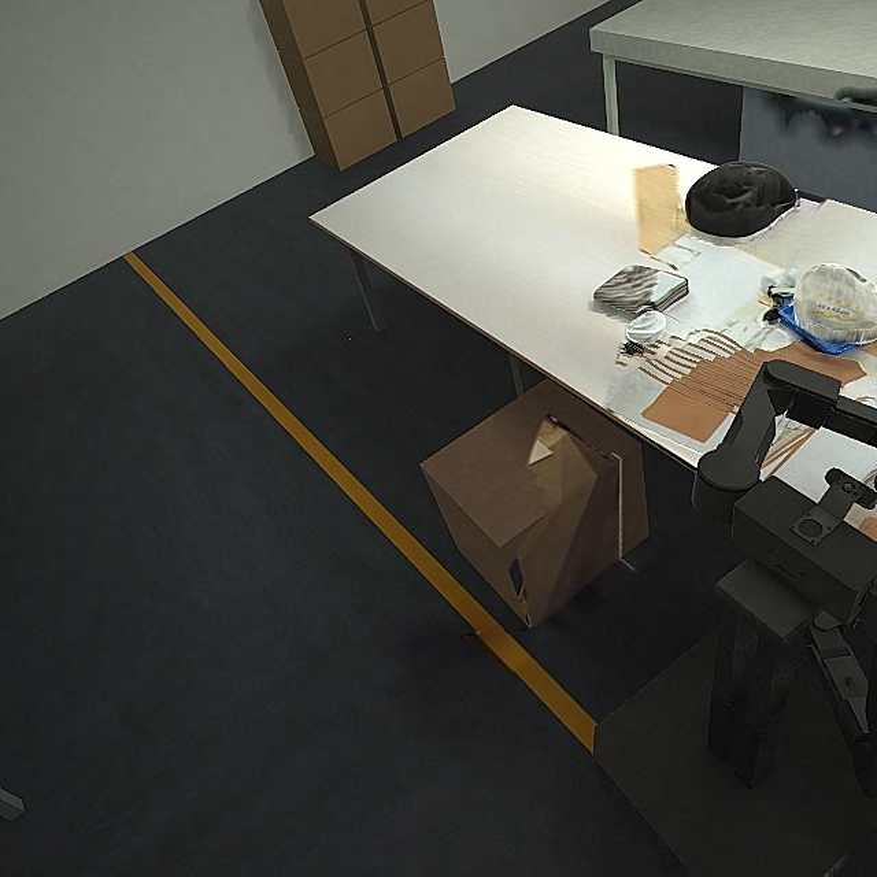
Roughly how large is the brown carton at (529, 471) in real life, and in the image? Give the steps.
Physical size ≈ 71.3 cm
Endpoints: (487, 418), (605, 568)
Apparent size = sqrt((605 - 487)^2 + (568 - 418)^2) = 191 px
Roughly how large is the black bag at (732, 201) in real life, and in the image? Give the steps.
Physical size ≈ 40.7 cm
Endpoints: (689, 223), (785, 175)
Apparent size = sqrt((785 - 689)^2 + (223 - 175)^2) = 107 px
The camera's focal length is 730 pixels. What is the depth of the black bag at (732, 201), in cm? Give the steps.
Distance = focal length * physical size / apparent size = 730 * 40.7 / 107 = 277.7 cm
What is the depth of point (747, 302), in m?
2.477
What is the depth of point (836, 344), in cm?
221.9
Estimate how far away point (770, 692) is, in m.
1.517
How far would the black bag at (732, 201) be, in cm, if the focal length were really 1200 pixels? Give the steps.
Distance = focal length * physical size / apparent size = 1200 * 40.7 / 107 = 456.4 cm
